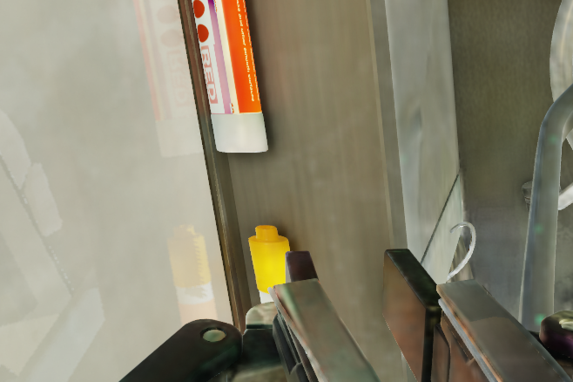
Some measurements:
* **the spot at x=304, y=8 from gripper fingertips (inches):** 4
* **wrist frame vert delta from the gripper axis to the spot at x=52, y=98 (inches; use signs: + is up):** 2
* **the spot at x=52, y=98 camera range (inches):** 7
* **the spot at x=186, y=291 horizontal side vs hand:** left
* **required lateral move for the spot at x=52, y=98:** left
* **Up/down (gripper camera) from the gripper axis to the spot at x=186, y=291:** down
